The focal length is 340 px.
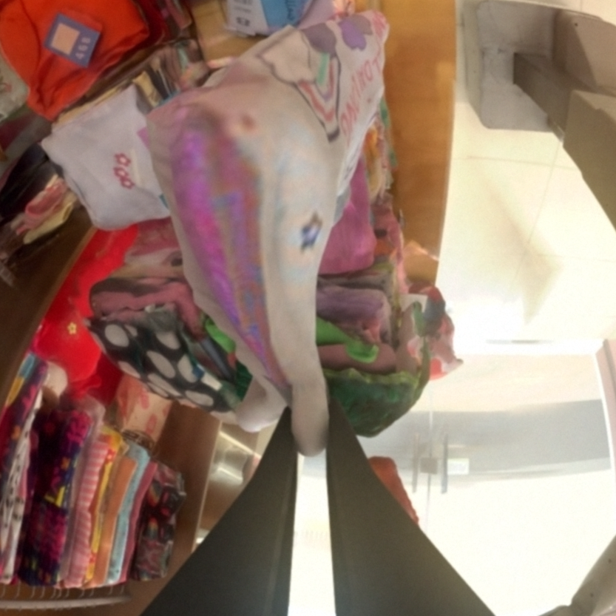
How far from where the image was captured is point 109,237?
2.550 feet

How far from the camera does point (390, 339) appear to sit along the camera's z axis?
41.5 centimetres

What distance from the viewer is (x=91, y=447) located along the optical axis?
67.9 centimetres

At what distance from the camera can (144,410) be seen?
1022mm

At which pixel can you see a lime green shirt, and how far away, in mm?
(330, 335), 326 mm

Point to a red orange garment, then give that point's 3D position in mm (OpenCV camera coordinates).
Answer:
[92, 18], at (-237, -322, 224)

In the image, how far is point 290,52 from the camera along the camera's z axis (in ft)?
0.195

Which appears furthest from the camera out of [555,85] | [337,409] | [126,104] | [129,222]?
[555,85]

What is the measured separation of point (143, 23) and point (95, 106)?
0.358 feet

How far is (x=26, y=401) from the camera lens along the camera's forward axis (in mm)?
483

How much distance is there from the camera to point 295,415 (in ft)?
0.259

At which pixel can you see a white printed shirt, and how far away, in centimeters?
[288, 140], 5.1 centimeters

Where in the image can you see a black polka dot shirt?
(162, 347)

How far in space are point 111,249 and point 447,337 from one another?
2.753ft

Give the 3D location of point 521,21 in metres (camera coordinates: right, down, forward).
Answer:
(0.668, -0.923, 0.656)

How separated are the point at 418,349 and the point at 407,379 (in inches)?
1.93

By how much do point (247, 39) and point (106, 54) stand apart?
0.562ft

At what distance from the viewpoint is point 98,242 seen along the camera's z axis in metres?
0.753

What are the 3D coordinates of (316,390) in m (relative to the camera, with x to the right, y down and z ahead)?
(0.002, 0.020, 0.080)

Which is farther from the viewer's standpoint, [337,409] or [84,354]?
[84,354]

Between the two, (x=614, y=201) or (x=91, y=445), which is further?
(x=91, y=445)
